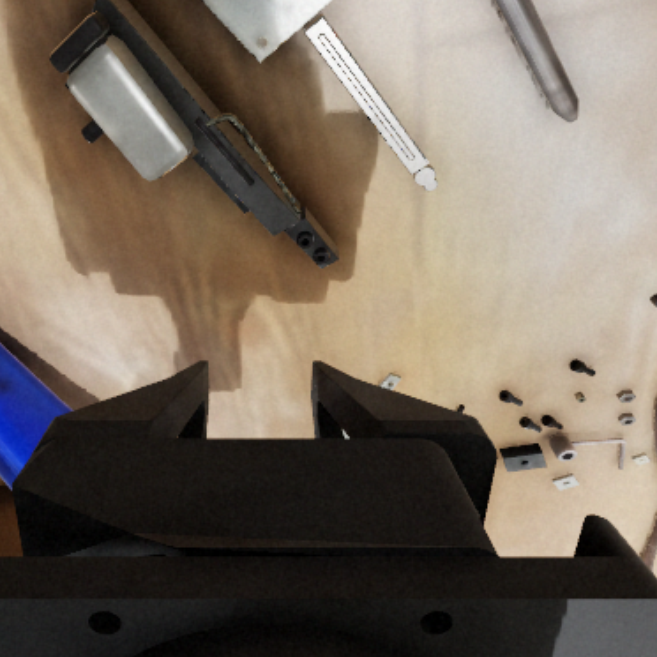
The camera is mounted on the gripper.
Prompt: Which is closer to where the photo was taken from, the spot at <334, 53> or the spot at <94, 415>?
[A] the spot at <94, 415>
[B] the spot at <334, 53>
Response: [A]

Prompt: Along the viewing direction, how far away is the metal bracket at <256, 4>?
[A] 8.1 inches
[B] 4.6 inches
Response: [B]

Prompt: Depth check: which is nearer the camera, the spot at <242, 581> or the spot at <234, 400>?
[A] the spot at <242, 581>
[B] the spot at <234, 400>
Response: [A]

Prompt: Need the closer of the spot at <260, 29> and the spot at <43, 138> to the camera.
[A] the spot at <43, 138>
[B] the spot at <260, 29>
Response: [B]

Prompt: Tell me the distance between the metal bracket at <256, 4> and the spot at <43, 138>.
[A] 2.0 inches
[B] 5.1 inches
[C] 3.2 inches
Response: [C]

Prompt: how far away is the spot at <520, 354> from the camera in this shot
[A] 9.1 inches
[B] 35.3 inches
[C] 4.6 inches
[D] 17.9 inches
Response: [A]

